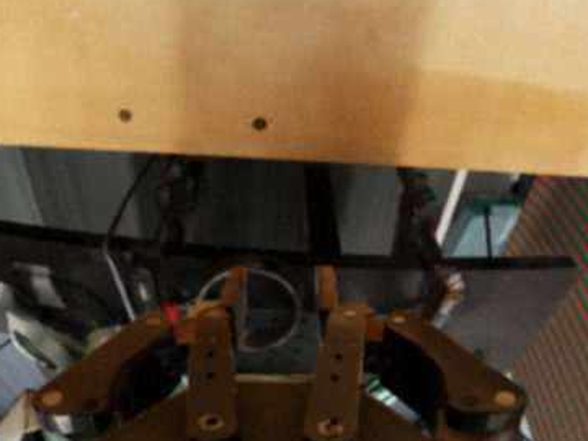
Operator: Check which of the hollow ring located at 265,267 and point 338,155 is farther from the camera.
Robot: The hollow ring located at 265,267
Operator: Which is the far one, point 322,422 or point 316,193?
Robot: Point 316,193
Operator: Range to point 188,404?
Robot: 10.1 centimetres
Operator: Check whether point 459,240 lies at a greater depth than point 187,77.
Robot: Yes
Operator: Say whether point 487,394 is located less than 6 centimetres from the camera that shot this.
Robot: No
